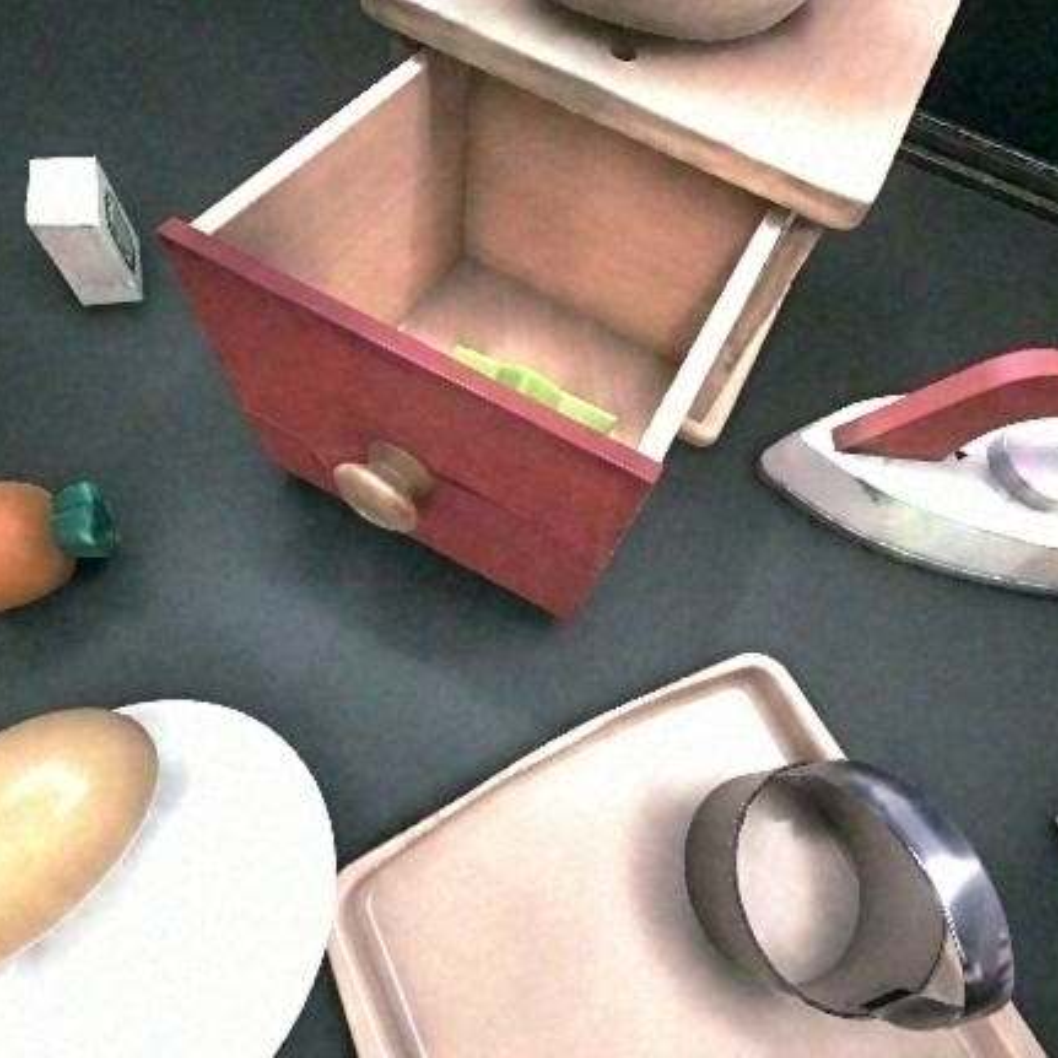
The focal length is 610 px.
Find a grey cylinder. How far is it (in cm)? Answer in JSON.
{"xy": [889, 855], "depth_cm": 16.6}
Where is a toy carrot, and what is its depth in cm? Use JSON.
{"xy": [13, 524], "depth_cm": 15.9}
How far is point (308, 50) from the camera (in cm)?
33.4
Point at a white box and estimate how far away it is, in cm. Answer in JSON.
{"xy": [67, 197], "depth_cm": 21.4}
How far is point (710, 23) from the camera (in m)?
0.162
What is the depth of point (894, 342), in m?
0.292
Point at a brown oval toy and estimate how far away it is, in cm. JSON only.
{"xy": [25, 821], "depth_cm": 12.4}
